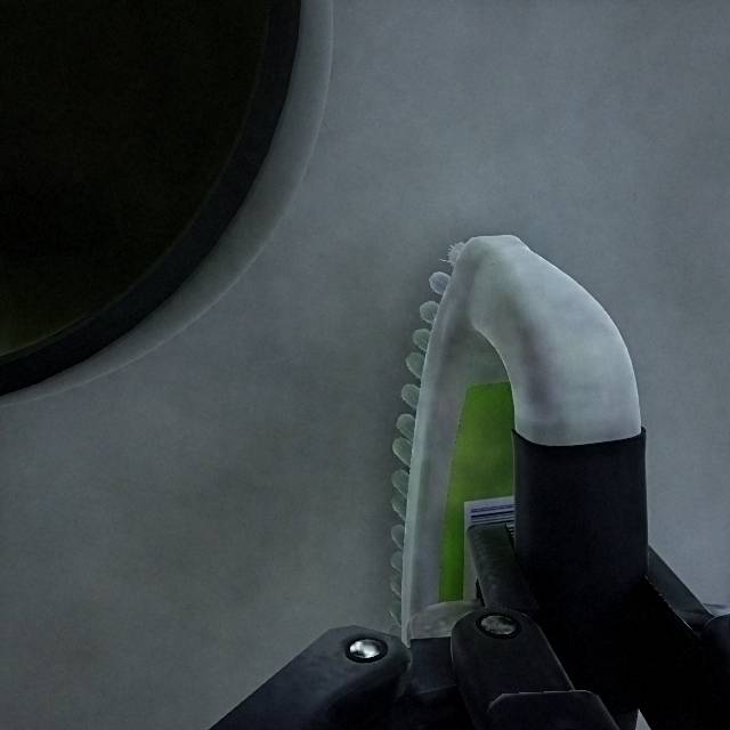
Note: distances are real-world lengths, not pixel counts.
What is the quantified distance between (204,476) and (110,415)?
0.03 m

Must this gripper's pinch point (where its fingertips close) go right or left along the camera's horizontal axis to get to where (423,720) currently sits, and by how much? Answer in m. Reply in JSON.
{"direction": "left", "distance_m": 0.028}

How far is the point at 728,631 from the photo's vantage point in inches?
4.60

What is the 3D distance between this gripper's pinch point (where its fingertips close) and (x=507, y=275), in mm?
57

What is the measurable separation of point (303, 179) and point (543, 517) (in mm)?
102

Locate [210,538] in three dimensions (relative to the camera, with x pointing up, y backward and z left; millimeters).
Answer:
(-43, -215, 38)

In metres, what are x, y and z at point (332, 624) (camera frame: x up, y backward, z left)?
(-0.067, -0.226, 0.008)

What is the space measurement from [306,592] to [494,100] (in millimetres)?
129

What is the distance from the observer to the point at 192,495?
0.696ft

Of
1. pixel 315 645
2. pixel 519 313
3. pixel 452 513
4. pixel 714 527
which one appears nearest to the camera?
pixel 315 645

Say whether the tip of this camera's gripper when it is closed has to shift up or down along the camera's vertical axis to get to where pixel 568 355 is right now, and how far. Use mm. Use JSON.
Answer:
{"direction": "up", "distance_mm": 40}

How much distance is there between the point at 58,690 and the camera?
0.712 feet

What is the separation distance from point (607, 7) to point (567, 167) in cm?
3.7

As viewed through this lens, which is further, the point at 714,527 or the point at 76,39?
the point at 714,527

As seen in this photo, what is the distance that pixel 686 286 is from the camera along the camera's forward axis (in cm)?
22.3

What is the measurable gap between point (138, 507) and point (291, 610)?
0.155 ft

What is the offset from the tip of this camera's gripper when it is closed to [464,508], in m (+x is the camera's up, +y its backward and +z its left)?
(0.010, -0.007, 0.015)

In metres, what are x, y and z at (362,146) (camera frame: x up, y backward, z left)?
(0.050, -0.201, 0.001)

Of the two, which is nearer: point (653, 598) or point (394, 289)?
point (653, 598)

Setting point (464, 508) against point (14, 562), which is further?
point (14, 562)

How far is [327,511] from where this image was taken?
0.22 metres

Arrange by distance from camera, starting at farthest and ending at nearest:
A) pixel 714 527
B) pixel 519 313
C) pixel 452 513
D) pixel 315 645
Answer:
pixel 714 527, pixel 452 513, pixel 519 313, pixel 315 645

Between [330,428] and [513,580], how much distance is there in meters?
0.09

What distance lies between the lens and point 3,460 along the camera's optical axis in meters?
0.20

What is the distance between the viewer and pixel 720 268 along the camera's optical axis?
0.22 meters

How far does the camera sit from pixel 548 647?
114 millimetres

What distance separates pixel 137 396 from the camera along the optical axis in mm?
205
